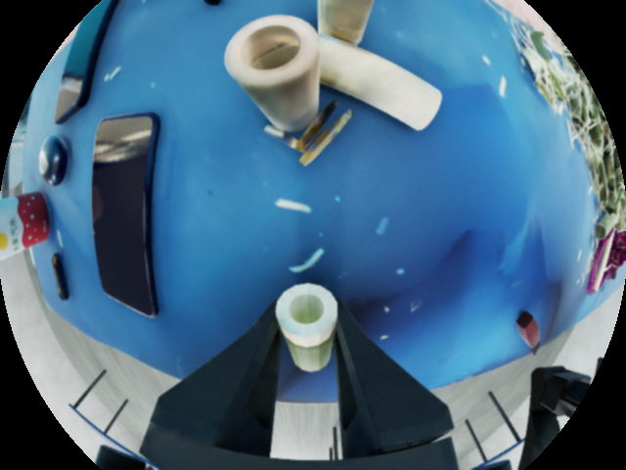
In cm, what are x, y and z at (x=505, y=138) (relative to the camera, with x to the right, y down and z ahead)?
(13.6, -6.8, 10.1)

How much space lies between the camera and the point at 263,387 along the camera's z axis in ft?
0.254

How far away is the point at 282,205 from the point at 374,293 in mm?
78

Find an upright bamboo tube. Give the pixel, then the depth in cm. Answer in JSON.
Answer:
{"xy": [259, 58], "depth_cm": 5.6}

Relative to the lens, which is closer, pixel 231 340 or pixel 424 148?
pixel 424 148

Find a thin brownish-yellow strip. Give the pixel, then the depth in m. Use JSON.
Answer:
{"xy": [337, 126], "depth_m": 0.103}

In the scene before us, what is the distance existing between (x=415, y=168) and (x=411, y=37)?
3.55 inches

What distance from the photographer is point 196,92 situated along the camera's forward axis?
0.100m

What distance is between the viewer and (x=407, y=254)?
0.406 feet

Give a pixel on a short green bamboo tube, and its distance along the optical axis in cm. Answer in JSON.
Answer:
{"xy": [303, 303], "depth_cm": 10.0}

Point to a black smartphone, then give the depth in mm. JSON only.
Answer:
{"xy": [124, 245], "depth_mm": 119}

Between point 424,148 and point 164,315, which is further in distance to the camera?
point 164,315

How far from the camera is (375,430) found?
0.101ft

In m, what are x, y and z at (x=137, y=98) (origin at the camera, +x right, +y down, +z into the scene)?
(-0.126, -0.098, 0.098)

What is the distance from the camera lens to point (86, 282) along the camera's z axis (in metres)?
0.140

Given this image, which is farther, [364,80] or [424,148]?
[424,148]

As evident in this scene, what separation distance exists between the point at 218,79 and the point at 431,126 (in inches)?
5.08

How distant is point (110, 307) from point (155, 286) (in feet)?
0.323

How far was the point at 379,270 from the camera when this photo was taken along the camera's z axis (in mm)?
127

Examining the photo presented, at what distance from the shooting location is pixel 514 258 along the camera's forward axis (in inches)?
4.87

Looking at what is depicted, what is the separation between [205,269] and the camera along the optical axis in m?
0.129
